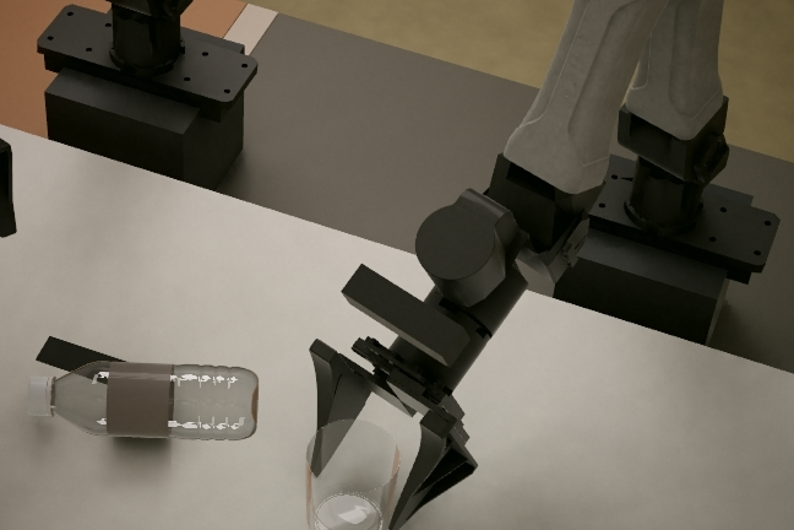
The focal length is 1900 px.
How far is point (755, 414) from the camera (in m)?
1.532
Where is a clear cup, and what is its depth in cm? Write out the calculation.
Position in the image: (347, 450)
Edge pixels: (306, 474), (398, 474)
Size in pixels = 398 − 306 = 92 px
Physical size ≈ 6.6 cm
Distance from the camera = focal length × physical size ÷ size in pixels = 1900 × 6.6 ÷ 92 = 136.3 cm
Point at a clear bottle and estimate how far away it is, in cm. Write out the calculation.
Position in the image: (86, 390)
Edge pixels: (46, 396), (258, 404)
Size in pixels = √((258 − 46)² + (404 − 396)²) = 212 px
Physical size ≈ 16.2 cm
Distance from the camera = focal length × physical size ÷ size in pixels = 1900 × 16.2 ÷ 212 = 145.2 cm
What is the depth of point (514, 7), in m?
3.080
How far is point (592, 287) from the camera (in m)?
1.662
